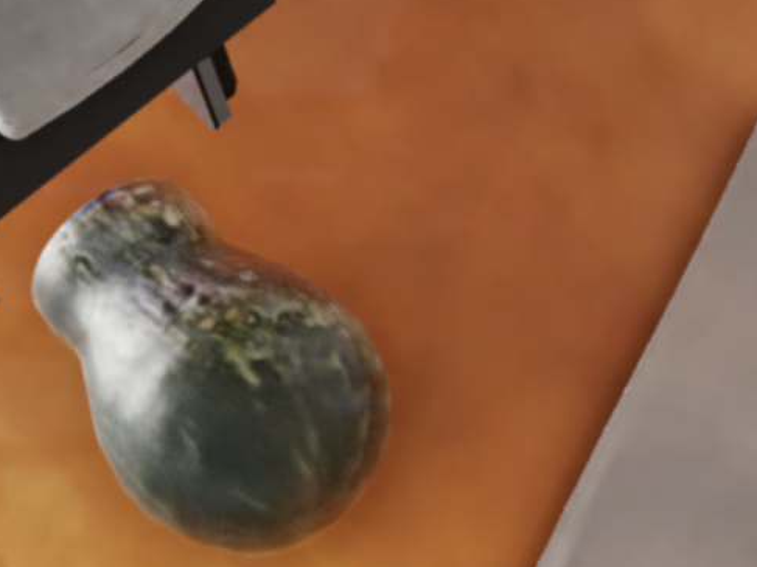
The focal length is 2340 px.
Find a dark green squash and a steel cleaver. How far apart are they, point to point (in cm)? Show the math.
Dark green squash: at (268, 415), depth ≈ 73.0 cm
Steel cleaver: at (648, 560), depth ≈ 80.1 cm
Gap in the image plane ≈ 13.8 cm
Depth gap = 80.1 − 73.0 = 7.1 cm
Straight-line distance = √(gap in the image plane² + depth gap²) = √(13.8² + 7.1²) = 15.5 cm
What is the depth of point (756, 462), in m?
0.81
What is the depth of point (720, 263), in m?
0.82
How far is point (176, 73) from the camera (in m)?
0.57
